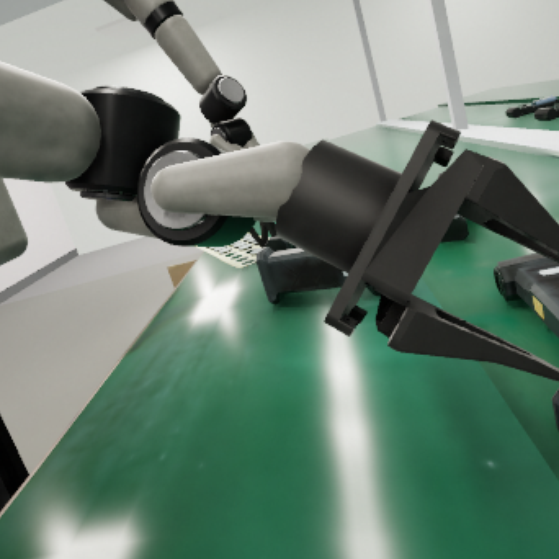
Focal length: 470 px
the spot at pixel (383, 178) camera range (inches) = 8.6
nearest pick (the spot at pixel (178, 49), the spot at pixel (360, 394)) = spot at pixel (360, 394)
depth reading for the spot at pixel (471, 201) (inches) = 7.7
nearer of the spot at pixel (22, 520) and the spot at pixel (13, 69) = spot at pixel (13, 69)
